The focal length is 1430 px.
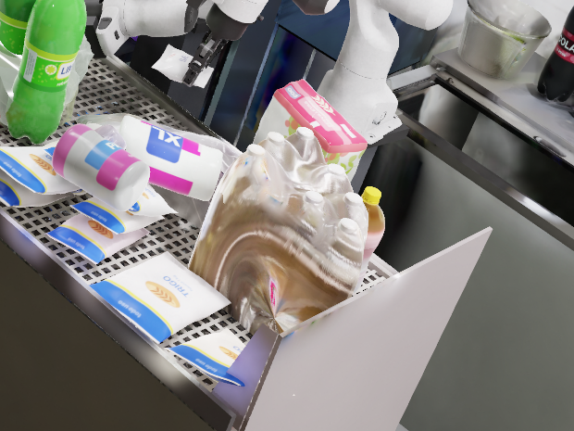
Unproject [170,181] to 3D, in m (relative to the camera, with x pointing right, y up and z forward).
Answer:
(-0.201, 0.059, 2.473)

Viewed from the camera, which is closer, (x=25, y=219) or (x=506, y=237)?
(x=25, y=219)

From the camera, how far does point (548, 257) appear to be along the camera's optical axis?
344.1cm

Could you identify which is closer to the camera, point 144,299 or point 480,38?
point 144,299

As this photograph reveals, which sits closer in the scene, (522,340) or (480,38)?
(522,340)

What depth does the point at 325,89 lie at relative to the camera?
305.9cm

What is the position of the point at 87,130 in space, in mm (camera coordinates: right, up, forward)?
(-332, 142, 2377)

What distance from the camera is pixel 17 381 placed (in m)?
2.473

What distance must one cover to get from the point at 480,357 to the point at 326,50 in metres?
0.986

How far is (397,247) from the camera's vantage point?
12.164 feet

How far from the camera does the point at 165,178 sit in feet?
8.104

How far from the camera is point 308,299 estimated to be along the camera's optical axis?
2307 mm

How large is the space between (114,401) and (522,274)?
1.460 meters

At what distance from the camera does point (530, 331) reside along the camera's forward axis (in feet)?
11.568

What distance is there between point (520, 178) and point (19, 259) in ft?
7.212

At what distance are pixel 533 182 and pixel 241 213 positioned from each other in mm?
2034

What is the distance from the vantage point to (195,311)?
7.682 ft
